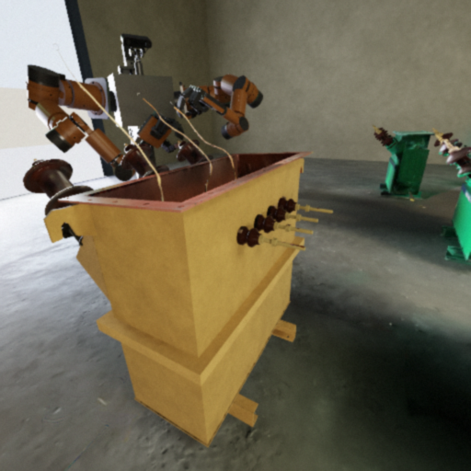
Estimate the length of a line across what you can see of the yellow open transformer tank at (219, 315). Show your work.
Actual size ≈ 87.9 cm
Endpoints: (173, 169), (254, 422)
Size in pixels = √((254 − 173)² + (422 − 169)²) = 266 px
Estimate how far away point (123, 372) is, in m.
1.10
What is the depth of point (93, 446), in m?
0.85
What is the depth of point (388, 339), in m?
1.23
